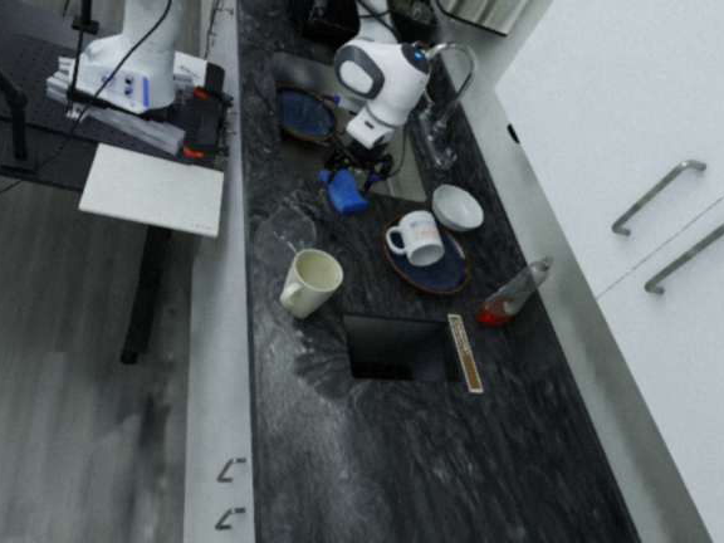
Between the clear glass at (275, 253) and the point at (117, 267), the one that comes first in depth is the clear glass at (275, 253).
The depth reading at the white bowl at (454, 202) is 141.6 centimetres.
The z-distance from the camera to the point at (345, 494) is 85.5 centimetres.
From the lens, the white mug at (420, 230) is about 117.9 centimetres away.
